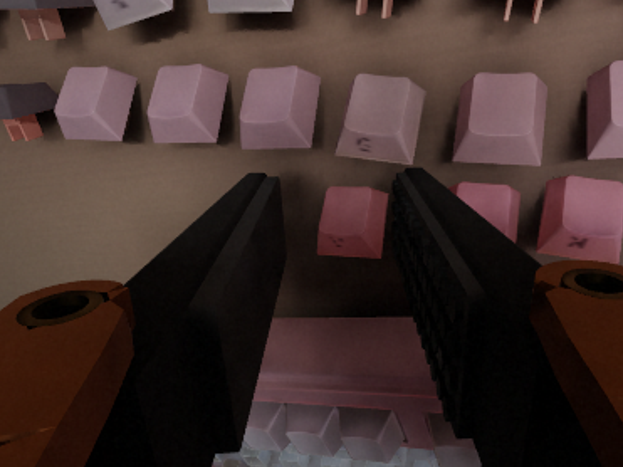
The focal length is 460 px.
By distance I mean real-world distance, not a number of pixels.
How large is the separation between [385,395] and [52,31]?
12.6cm

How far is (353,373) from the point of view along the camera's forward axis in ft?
0.43

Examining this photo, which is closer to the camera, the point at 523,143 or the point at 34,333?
the point at 34,333

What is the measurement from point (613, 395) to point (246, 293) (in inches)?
1.88

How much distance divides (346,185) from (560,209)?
5.6 centimetres

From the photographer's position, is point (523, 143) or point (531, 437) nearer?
point (531, 437)

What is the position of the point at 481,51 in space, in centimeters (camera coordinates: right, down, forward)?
(3.7, -3.9, 9.9)

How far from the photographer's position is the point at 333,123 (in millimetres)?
121

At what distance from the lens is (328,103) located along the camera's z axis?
4.66 inches

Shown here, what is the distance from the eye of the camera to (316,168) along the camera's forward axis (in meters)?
0.13

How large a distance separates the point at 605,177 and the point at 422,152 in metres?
0.04

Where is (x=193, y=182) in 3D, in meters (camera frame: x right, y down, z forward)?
(-0.035, -0.015, 0.149)

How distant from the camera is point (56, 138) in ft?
0.52

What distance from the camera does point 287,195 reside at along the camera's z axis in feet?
0.46

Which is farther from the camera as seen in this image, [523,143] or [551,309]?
[523,143]

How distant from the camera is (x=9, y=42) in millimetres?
142

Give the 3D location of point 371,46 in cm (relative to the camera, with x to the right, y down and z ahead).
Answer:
(1.4, -4.2, 10.7)

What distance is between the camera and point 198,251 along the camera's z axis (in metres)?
0.06

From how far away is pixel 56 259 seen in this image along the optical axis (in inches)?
7.78

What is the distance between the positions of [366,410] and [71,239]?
0.422ft

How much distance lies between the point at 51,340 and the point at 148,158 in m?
0.12
